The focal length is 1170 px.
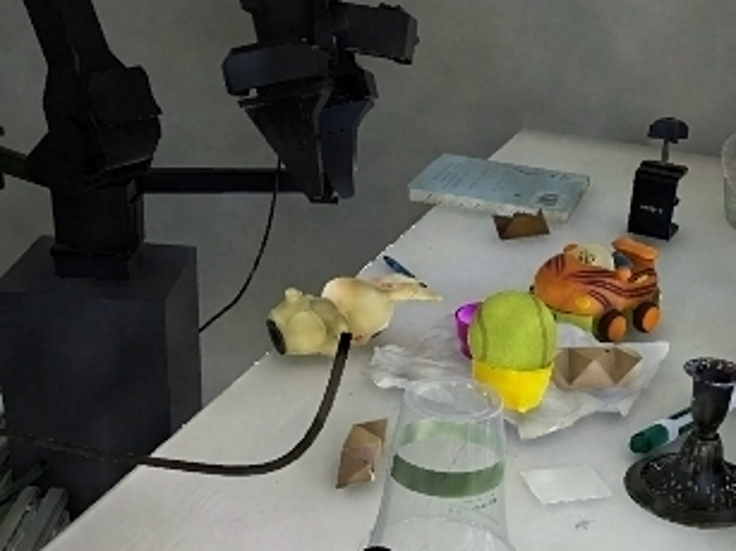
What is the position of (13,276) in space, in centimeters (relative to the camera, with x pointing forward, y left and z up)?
(105.5, 29.5, -0.5)

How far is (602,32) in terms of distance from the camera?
5.231 ft

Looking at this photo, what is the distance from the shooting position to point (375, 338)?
960 millimetres

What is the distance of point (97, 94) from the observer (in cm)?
98.9

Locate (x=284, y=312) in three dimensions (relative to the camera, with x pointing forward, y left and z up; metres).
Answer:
(0.907, 0.061, -0.030)

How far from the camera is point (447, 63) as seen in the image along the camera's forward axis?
168.5 centimetres

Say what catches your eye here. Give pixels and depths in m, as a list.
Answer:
- light blue book (519, 183): 1.347 m
- black candlestick (701, 458): 0.724 m
- light brown angular block (581, 370): 0.867 m
- orange tiger toy car (598, 305): 0.958 m
- yellow bunny toy (293, 315): 0.899 m

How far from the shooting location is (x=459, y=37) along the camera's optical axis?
1.67 meters

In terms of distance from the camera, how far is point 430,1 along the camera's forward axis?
166.7cm

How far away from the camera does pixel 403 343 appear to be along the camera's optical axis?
0.95 metres

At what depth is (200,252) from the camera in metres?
1.92
